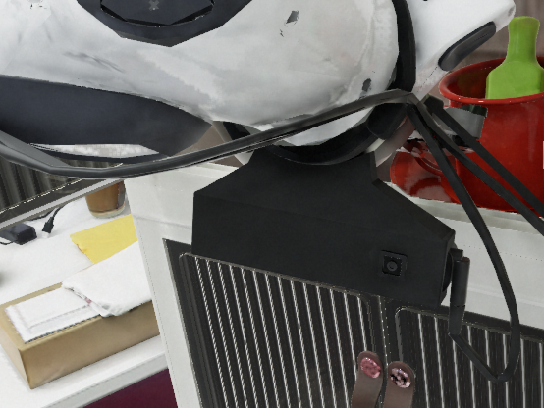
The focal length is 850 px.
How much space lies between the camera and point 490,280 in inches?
19.31

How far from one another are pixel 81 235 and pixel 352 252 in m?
1.561

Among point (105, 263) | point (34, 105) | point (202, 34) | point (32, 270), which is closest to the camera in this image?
point (202, 34)

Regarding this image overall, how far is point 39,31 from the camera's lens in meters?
0.286

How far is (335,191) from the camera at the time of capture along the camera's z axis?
406 mm

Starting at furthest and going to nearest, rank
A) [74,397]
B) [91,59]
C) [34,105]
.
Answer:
[74,397] → [34,105] → [91,59]

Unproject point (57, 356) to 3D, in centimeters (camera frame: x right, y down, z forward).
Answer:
(-35.4, 25.3, 142.3)

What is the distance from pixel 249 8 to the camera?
0.251 m

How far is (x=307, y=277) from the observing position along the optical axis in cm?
41.3

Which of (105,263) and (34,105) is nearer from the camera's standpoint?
(34,105)

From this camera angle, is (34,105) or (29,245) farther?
(29,245)

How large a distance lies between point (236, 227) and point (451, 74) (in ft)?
0.775

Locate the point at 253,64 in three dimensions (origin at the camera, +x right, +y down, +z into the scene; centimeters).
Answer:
(-0.6, -4.4, 26.9)

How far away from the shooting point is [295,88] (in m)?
0.295

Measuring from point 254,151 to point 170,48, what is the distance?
6.85 inches

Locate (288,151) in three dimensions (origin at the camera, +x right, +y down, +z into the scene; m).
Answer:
(0.008, -0.025, 0.399)

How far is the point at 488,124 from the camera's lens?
53.5cm

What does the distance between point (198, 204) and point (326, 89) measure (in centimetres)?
13.7

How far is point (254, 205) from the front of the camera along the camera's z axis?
0.416m

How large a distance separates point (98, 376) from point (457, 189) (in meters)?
1.147

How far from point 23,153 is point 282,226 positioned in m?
0.148

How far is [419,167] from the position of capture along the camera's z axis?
2.007ft

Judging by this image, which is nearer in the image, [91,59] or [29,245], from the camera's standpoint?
[91,59]
